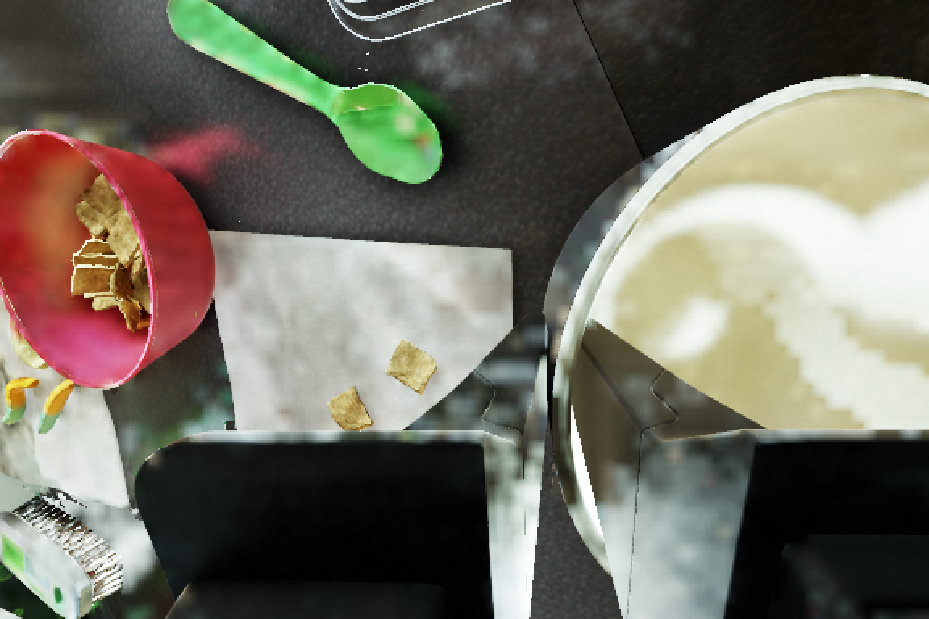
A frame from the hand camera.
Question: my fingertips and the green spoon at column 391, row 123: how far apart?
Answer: 12 centimetres

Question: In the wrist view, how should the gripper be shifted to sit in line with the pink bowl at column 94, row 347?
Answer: left by 23 centimetres, down by 7 centimetres

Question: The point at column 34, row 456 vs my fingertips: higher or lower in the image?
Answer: lower

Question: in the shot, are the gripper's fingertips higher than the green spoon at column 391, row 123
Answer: no

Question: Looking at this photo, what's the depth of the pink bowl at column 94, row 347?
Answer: 24 centimetres

